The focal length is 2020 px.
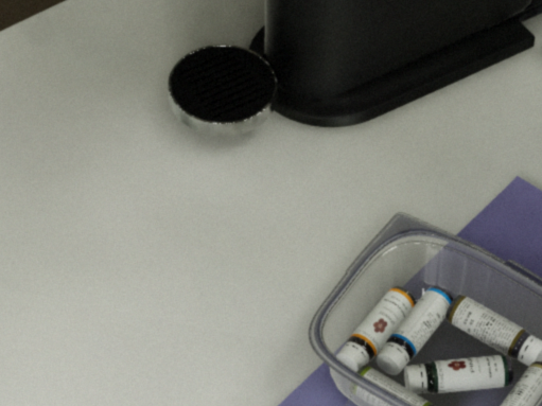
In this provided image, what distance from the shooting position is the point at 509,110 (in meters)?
1.70

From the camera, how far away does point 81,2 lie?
1.78 meters

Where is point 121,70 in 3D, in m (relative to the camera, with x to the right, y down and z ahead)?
(-0.128, -0.113, 1.726)

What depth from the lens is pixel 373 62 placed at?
1.68 metres

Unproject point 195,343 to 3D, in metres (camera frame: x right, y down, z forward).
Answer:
(-0.057, 0.108, 1.541)

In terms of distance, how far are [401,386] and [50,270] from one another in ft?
0.98

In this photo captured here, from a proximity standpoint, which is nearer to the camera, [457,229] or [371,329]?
[371,329]

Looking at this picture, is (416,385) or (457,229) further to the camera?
(457,229)

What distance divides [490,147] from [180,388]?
347 mm

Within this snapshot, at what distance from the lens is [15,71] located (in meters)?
1.73

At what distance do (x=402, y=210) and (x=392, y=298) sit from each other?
114 mm

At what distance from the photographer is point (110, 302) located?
5.138 feet

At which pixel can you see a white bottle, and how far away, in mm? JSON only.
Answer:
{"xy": [412, 324], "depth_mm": 1520}

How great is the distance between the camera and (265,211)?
1.63m

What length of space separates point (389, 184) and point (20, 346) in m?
0.33

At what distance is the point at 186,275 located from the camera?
1.58m

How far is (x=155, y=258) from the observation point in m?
1.59

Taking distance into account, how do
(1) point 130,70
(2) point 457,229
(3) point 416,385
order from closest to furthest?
1. (3) point 416,385
2. (2) point 457,229
3. (1) point 130,70
